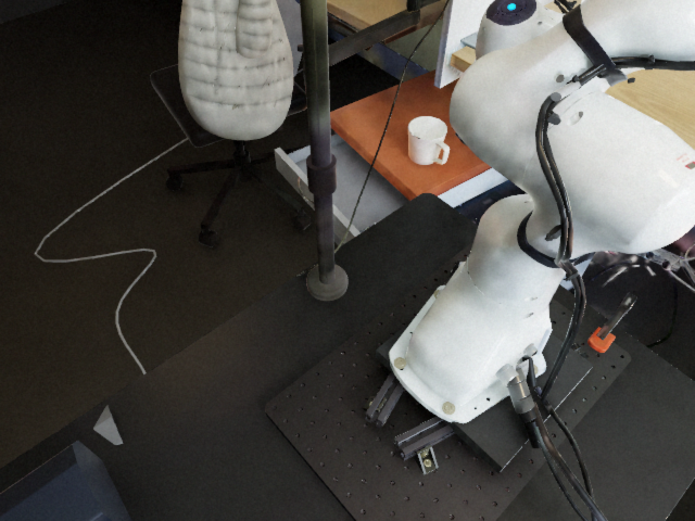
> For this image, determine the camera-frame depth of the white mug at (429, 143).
125.4cm.
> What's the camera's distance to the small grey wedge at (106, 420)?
71.1cm.
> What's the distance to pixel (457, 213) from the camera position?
97.5cm.
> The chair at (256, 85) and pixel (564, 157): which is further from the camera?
The chair at (256, 85).
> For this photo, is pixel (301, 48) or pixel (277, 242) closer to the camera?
Pixel (301, 48).
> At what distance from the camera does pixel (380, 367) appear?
76.1cm.
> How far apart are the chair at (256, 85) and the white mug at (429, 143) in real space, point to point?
45.4cm.
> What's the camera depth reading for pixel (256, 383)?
75.4cm.
